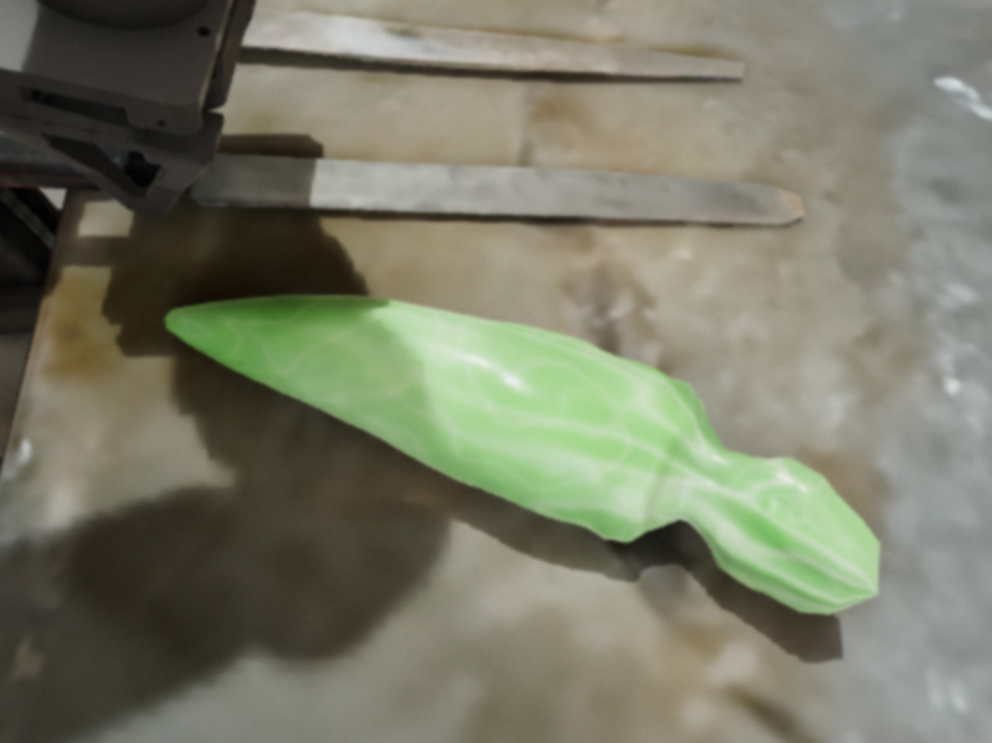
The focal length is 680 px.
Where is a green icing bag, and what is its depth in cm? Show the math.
Pixel: (384, 369)
Endpoints: (233, 300), (878, 549)
Size in pixels = sqrt((878 - 233)^2 + (549 - 300)^2) = 691 px
Physical size ≈ 21.9 cm
Distance = focal length * physical size / size in pixels = 680 * 21.9 / 691 = 21.6 cm
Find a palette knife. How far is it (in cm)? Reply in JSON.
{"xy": [359, 179], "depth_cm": 29.9}
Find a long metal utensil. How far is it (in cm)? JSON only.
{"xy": [452, 54], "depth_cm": 33.6}
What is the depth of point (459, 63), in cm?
33.4
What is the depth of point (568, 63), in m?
0.337
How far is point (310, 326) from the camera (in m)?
0.223
